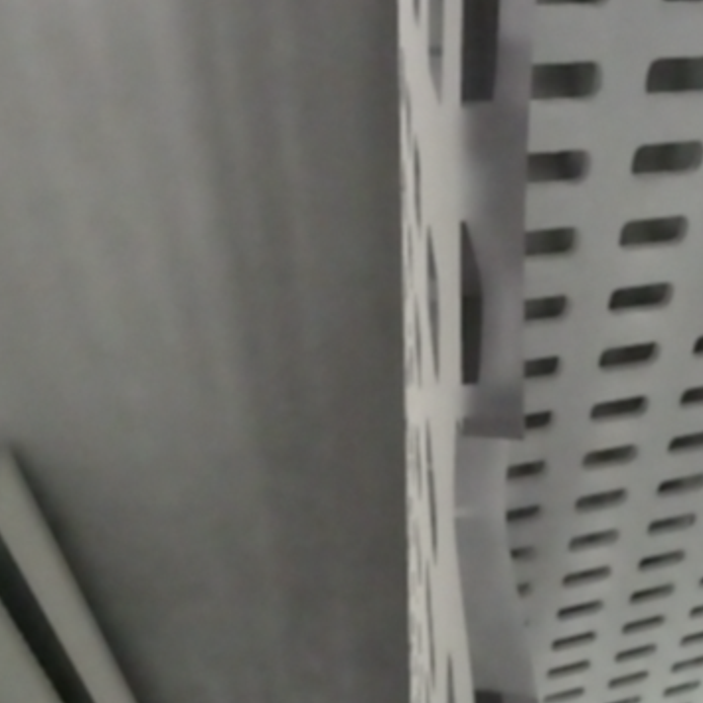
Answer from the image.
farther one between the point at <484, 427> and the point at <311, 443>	the point at <311, 443>
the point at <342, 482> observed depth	12.7 centimetres
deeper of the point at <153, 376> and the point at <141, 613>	the point at <141, 613>
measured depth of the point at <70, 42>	9.2 centimetres
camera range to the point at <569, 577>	15.0 centimetres
